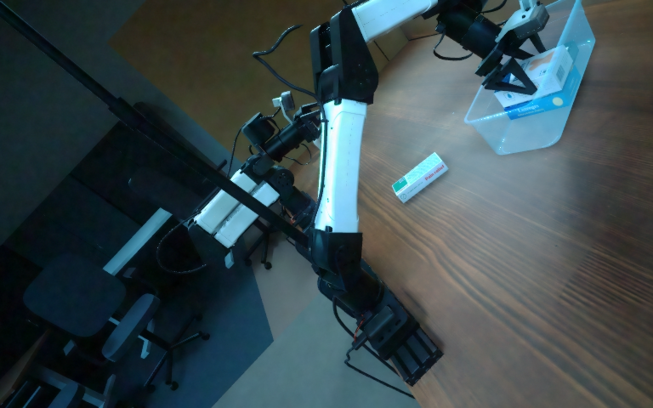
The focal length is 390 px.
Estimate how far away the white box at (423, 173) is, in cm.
79.3
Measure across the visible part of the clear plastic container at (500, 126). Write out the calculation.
True size ~ 29.6 cm
Edge pixels: (491, 147), (590, 26)
Size in pixels = sqrt((590 - 491)**2 + (147 - 26)**2) = 156 px
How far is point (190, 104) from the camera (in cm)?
140.4
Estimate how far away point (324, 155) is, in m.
0.589
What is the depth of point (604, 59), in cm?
69.9
